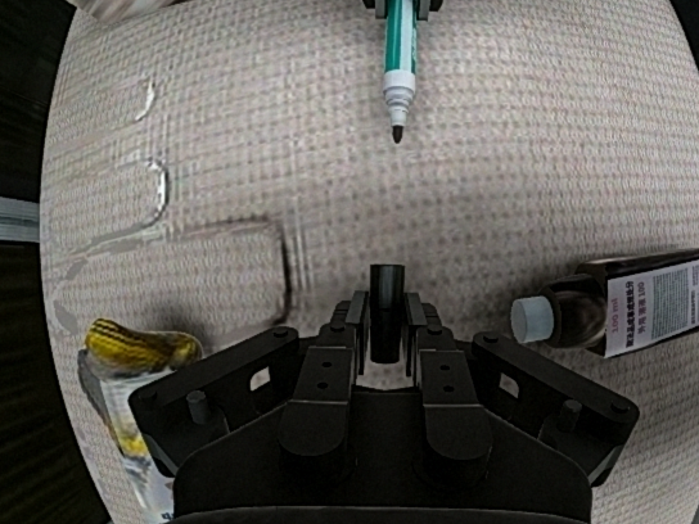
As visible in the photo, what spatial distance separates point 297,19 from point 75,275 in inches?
9.97

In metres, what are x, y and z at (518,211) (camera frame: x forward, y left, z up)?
(0.184, -0.099, 0.030)

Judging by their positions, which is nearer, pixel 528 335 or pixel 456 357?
pixel 456 357

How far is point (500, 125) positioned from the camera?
18.4 centimetres

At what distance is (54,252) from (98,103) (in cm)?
12.7

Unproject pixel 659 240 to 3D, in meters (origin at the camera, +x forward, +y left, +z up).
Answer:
(0.172, -0.217, 0.014)

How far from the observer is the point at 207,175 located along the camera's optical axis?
20.3cm

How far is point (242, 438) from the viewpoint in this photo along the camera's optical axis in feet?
0.209

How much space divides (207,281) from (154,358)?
62 mm

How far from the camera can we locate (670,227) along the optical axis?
6.72 inches

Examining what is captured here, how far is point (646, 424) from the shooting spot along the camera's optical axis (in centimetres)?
17.3

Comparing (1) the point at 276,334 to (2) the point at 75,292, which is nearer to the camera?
(1) the point at 276,334

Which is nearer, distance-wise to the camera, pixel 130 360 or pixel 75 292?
pixel 130 360

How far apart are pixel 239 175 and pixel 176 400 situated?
0.155 metres

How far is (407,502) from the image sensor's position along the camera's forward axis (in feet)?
0.158

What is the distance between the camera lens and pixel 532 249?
7.21 inches

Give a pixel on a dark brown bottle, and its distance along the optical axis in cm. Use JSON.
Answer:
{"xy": [628, 310], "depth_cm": 13.8}

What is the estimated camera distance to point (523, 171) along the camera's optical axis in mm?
183

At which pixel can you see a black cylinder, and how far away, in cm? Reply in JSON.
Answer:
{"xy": [382, 326], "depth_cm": 14.5}
